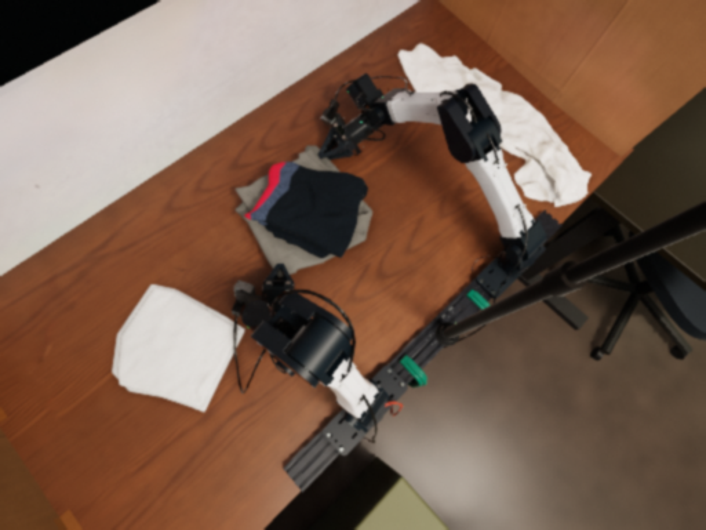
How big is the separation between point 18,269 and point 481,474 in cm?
160.4

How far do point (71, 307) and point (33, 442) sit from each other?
28.1cm

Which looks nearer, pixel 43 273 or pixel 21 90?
pixel 21 90

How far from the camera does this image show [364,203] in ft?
3.459

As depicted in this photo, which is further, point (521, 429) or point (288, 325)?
point (521, 429)

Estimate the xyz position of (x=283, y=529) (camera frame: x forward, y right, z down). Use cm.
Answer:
(146.1, -24.5, 93.1)

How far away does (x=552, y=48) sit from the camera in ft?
3.739

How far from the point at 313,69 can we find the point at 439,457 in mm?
1424

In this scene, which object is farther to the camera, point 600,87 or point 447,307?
point 600,87

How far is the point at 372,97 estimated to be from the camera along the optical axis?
1016mm

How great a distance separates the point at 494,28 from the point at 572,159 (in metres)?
0.468

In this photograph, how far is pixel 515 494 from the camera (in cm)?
155.7

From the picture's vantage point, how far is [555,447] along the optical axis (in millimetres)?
1624

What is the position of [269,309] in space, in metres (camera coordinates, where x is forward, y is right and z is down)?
(0.787, -0.158, 0.085)

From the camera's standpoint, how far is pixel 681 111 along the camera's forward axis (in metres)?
1.284

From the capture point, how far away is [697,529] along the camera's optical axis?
1568 millimetres

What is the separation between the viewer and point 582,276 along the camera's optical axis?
0.455 meters
